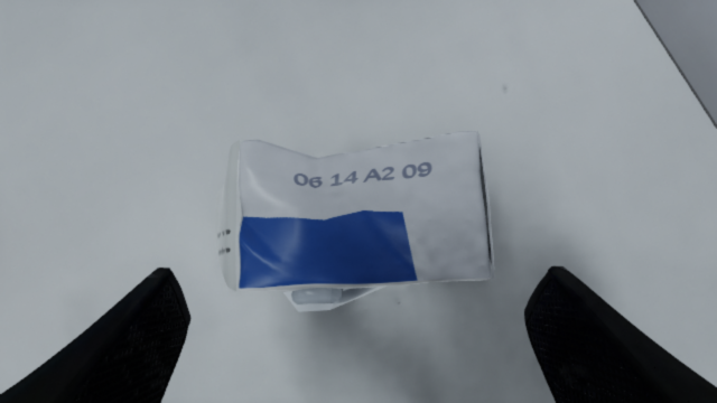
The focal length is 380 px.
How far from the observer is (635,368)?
0.072 metres

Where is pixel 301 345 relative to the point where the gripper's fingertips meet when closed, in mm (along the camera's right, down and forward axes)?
(-29, 47, 82)

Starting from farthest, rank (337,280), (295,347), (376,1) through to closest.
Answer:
(376,1) → (295,347) → (337,280)

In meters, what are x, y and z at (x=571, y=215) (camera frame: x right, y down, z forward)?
(0.112, 0.007, 0.201)

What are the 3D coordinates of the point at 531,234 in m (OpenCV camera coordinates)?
(0.090, 0.017, 0.200)

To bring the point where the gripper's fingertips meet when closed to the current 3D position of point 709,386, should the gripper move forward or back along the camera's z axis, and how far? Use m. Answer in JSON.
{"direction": "back", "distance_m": 0.042}

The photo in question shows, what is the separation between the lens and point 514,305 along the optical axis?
19.5 centimetres

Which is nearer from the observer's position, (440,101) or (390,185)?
(390,185)

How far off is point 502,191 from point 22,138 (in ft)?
0.841

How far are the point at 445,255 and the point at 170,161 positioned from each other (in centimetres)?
16.7

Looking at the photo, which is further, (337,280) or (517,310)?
(517,310)

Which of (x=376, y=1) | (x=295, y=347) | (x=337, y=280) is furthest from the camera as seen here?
(x=376, y=1)

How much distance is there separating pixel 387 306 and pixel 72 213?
17.0cm

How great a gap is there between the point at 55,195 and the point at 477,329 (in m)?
0.229

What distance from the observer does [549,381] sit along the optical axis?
0.100 metres

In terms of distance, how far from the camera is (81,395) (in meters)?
0.070

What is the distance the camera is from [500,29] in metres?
0.214

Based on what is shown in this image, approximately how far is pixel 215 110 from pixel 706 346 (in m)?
0.282

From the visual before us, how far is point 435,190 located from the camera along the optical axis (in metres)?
0.094

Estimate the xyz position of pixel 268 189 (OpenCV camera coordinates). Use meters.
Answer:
(-0.022, -0.003, 0.094)

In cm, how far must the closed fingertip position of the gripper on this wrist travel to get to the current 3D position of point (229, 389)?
12.2

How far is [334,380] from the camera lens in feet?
0.623

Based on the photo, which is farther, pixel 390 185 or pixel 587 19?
pixel 587 19

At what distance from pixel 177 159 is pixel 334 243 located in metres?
0.146

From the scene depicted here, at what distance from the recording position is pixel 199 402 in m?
0.188

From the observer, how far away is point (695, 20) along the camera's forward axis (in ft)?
0.643

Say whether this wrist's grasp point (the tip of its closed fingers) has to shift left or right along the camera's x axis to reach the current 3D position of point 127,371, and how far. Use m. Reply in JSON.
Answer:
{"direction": "left", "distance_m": 0.051}
